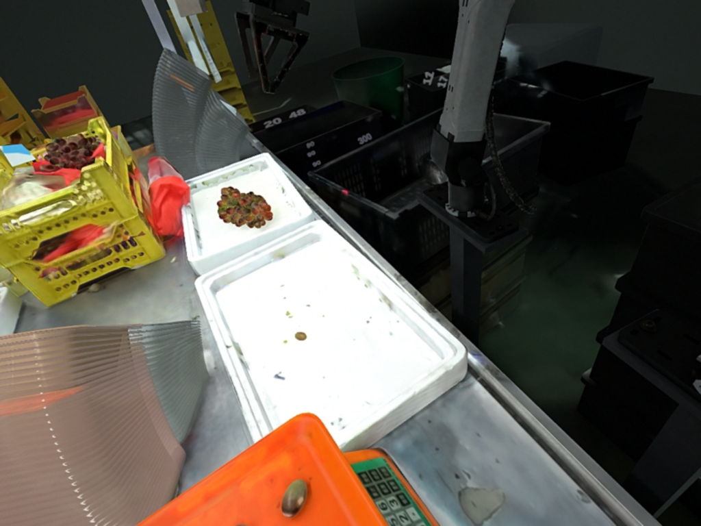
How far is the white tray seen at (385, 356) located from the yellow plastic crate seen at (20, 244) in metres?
0.798

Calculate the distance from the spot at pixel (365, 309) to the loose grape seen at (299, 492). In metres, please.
0.340

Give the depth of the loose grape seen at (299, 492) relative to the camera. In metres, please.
0.335

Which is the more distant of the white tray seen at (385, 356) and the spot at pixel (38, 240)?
spot at pixel (38, 240)

